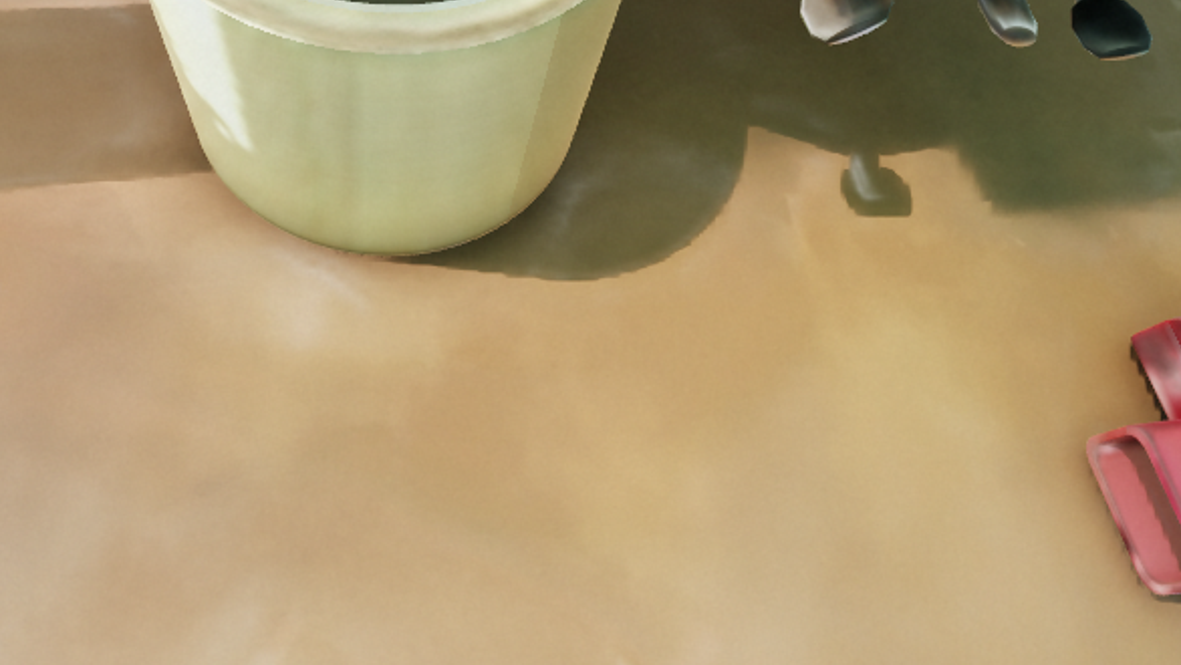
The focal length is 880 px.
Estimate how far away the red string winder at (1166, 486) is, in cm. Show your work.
True size ≈ 5.5 cm
Endpoints: (1166, 320), (1166, 593)
Size in pixels = 593 - 320 = 273 px
Depth = focal length * true size / size in pixels = 880 * 5.5 / 273 = 17.7 cm
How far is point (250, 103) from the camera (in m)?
0.150
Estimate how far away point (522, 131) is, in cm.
16.4
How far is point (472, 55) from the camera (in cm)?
13.4
